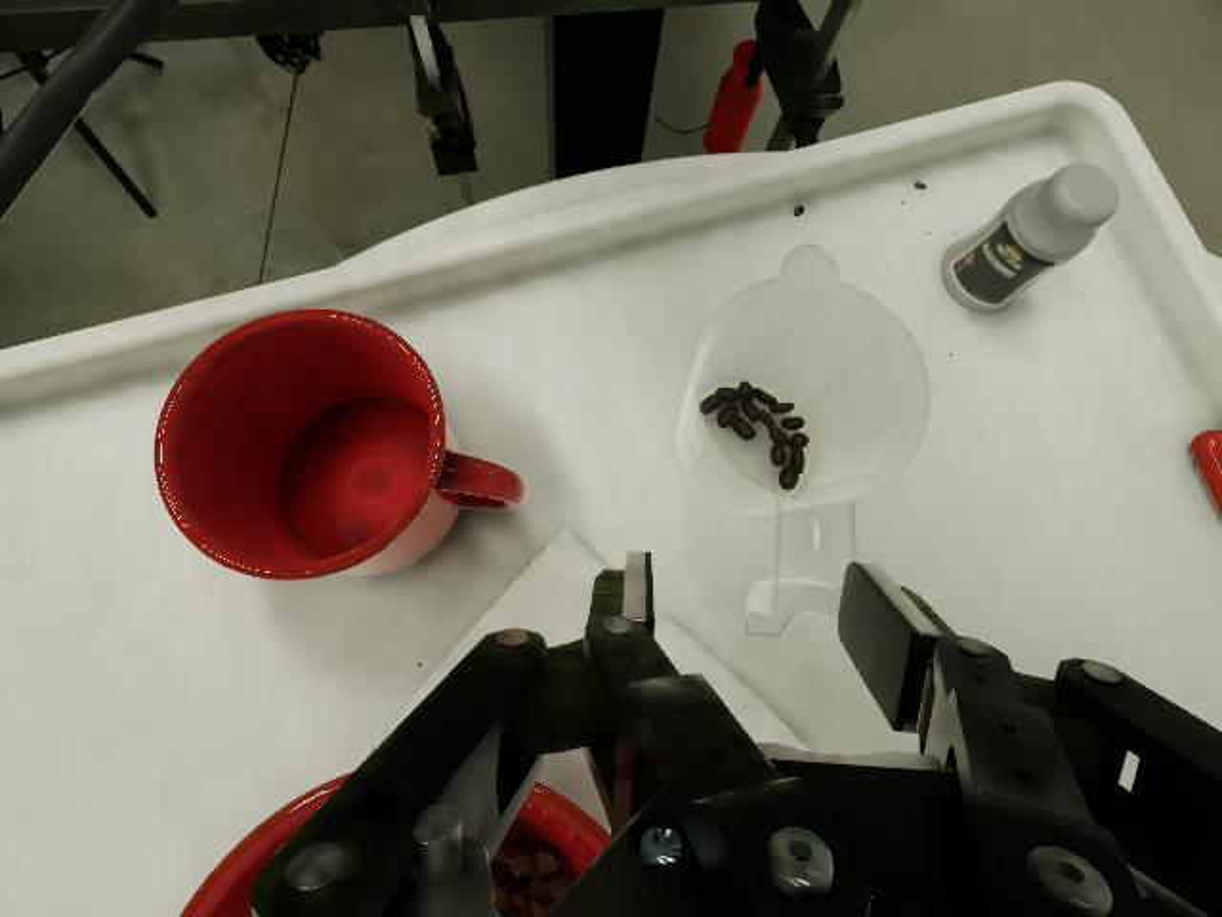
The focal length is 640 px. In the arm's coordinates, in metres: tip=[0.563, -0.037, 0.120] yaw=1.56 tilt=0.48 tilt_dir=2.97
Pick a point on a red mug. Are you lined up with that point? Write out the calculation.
Red mug: pixel (363, 493)
Spot straight below the gripper: (669, 596)
Offset right in the picture ≈ -0.136 m
Offset up in the picture ≈ 0.037 m
Picture right, in the arm's axes = (cos(yaw), sin(yaw)) = (cos(1.56), sin(1.56)) = (0.011, 1.000)
Picture up, in the arm's axes = (-sin(yaw), cos(yaw)) = (-1.000, 0.011)
Move = offset right × picture right + offset up × picture up = -0.136 × (0.011, 1.000) + 0.037 × (-1.000, 0.011) = (-0.038, -0.136) m
Goal = tip + move = (0.563, -0.037) + (-0.038, -0.136) = (0.525, -0.173) m
Length of the move = √((-0.038)² + (-0.136)²) = 0.141 m
Lined up (within 0.02 m)? 0.141 ≥ 0.02, so no
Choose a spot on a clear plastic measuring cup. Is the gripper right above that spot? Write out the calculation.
Clear plastic measuring cup: pixel (871, 390)
Spot straight below the gripper: (669, 596)
Offset right in the picture ≈ 0.067 m
Offset up in the picture ≈ 0.082 m
Picture right, in the arm's axes = (cos(yaw), sin(yaw)) = (cos(1.56), sin(1.56)) = (0.011, 1.000)
Picture up, in the arm's axes = (-sin(yaw), cos(yaw)) = (-1.000, 0.011)
Move = offset right × picture right + offset up × picture up = 0.067 × (0.011, 1.000) + 0.082 × (-1.000, 0.011) = (-0.081, 0.068) m
Goal = tip + move = (0.563, -0.037) + (-0.081, 0.068) = (0.482, 0.031) m
Length of the move = √((-0.081)² + 0.068²) = 0.106 m
Lined up (within 0.02 m)? 0.106 ≥ 0.02, so no
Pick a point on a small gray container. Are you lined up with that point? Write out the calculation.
Small gray container: pixel (982, 276)
Spot straight below the gripper: (669, 596)
Offset right in the picture ≈ 0.140 m
Offset up in the picture ≈ 0.158 m
Picture right, in the arm's axes = (cos(yaw), sin(yaw)) = (cos(1.56), sin(1.56)) = (0.011, 1.000)
Picture up, in the arm's axes = (-sin(yaw), cos(yaw)) = (-1.000, 0.011)
Move = offset right × picture right + offset up × picture up = 0.140 × (0.011, 1.000) + 0.158 × (-1.000, 0.011) = (-0.156, 0.142) m
Goal = tip + move = (0.563, -0.037) + (-0.156, 0.142) = (0.407, 0.105) m
Length of the move = √((-0.156)² + 0.142²) = 0.211 m
Lined up (within 0.02 m)? 0.211 ≥ 0.02, so no
